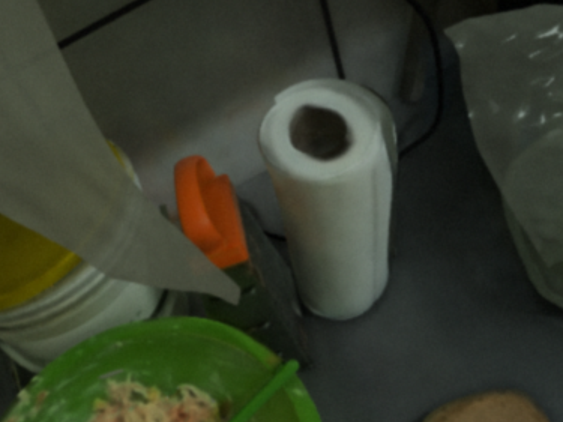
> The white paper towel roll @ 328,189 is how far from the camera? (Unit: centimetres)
47.0
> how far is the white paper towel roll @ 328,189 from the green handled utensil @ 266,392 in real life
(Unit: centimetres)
14.7
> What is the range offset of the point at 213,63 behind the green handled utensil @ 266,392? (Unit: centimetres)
20.0
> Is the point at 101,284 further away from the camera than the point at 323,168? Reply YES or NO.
YES
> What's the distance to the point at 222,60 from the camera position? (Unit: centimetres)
68.9
